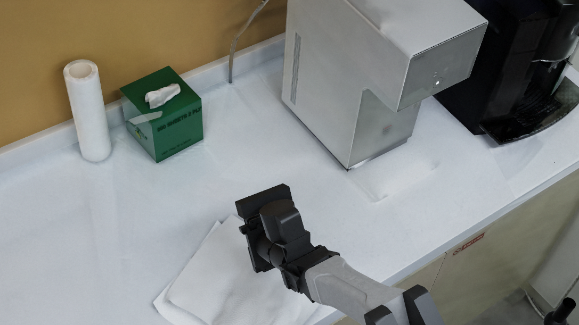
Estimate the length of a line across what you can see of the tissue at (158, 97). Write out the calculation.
Real size ≈ 7.0 cm
Endpoints: (146, 102), (180, 89)
Size in the image = √((180 − 146)² + (102 − 89)²) = 36 px
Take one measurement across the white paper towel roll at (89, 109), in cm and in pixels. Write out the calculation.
Real size ≈ 5.9 cm
Endpoints: (72, 113), (104, 107)
Size in the image = √((104 − 72)² + (113 − 107)²) = 33 px
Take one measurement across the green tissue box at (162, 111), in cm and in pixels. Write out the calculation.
Real size ≈ 16.1 cm
Endpoints: (144, 76), (182, 149)
Size in the image = √((182 − 144)² + (149 − 76)²) = 82 px
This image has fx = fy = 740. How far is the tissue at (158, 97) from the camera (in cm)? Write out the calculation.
Distance = focal length × real size / size in the image = 740 × 7.0 / 36 = 143.9 cm
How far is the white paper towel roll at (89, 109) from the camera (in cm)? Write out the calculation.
Distance = focal length × real size / size in the image = 740 × 5.9 / 33 = 132.3 cm
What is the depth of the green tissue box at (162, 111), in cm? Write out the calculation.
Distance = focal length × real size / size in the image = 740 × 16.1 / 82 = 145.3 cm
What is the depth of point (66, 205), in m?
1.406
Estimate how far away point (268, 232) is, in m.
1.160
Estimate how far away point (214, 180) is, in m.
1.481
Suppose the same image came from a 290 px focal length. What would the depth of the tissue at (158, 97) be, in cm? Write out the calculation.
Distance = focal length × real size / size in the image = 290 × 7.0 / 36 = 56.4 cm
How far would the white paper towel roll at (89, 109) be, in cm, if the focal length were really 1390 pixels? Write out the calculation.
Distance = focal length × real size / size in the image = 1390 × 5.9 / 33 = 248.5 cm
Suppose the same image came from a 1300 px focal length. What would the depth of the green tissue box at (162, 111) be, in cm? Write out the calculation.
Distance = focal length × real size / size in the image = 1300 × 16.1 / 82 = 255.2 cm
